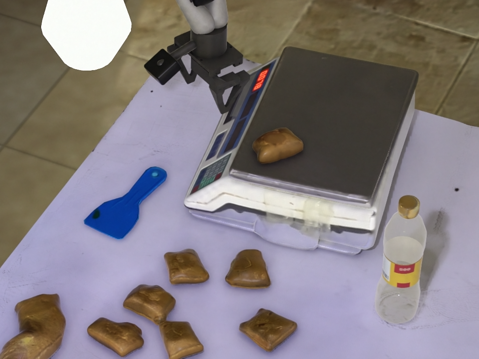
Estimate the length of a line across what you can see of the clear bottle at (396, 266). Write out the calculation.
True size ≈ 5.7 cm
Endpoints: (382, 265), (420, 270)
Size in the image = sqrt((420 - 382)^2 + (270 - 265)^2) = 38 px
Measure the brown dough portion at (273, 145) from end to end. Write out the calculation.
True size ≈ 7.0 cm
Endpoints: (255, 152), (297, 137)
Size in the image = sqrt((297 - 255)^2 + (152 - 137)^2) = 45 px
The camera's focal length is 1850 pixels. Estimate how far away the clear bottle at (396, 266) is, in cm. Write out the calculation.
Depth = focal length * true size / size in the image = 1850 * 5.7 / 38 = 277.5 cm
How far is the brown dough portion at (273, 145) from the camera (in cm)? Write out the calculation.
Depth = focal length * true size / size in the image = 1850 * 7.0 / 45 = 287.8 cm
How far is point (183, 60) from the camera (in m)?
3.28
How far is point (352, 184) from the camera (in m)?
2.88
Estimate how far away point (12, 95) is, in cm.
464.4
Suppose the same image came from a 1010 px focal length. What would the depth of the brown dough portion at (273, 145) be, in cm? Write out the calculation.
Depth = focal length * true size / size in the image = 1010 * 7.0 / 45 = 157.1 cm
